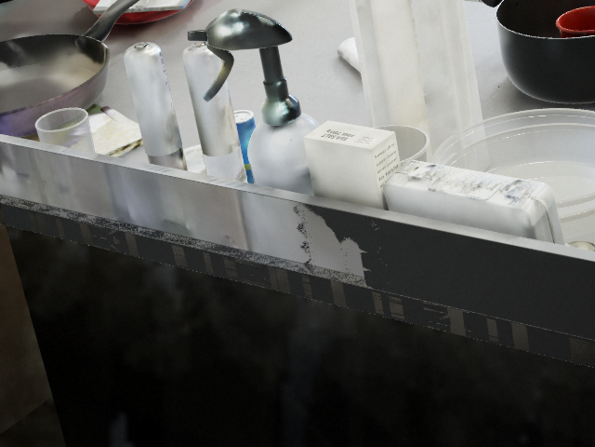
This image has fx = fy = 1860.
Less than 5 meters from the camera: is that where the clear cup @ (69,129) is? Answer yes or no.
Yes.
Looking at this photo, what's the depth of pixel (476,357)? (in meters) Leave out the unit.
2.34
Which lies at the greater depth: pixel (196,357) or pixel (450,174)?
pixel (196,357)
